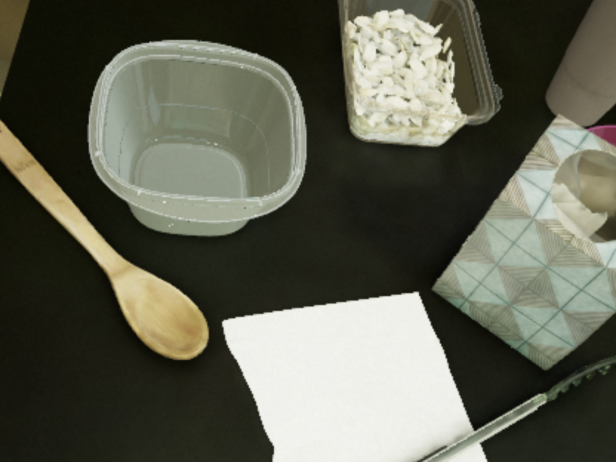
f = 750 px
distant one of the empty clear plastic container at pixel (172, 129), the wooden spoon at pixel (160, 301):
the empty clear plastic container
depth to the patterned tissue box at pixel (502, 288):
57.2 centimetres
distant one of the point at (410, 169), the point at (249, 344):
the point at (410, 169)
3D dist the point at (464, 458) to the patterned tissue box at pixel (502, 288):
12.8 centimetres
estimated depth of the point at (447, 326):
61.3 centimetres
foreground pick, the point at (265, 227) vs the point at (242, 437):
the point at (242, 437)
depth to the point at (464, 458):
55.2 centimetres
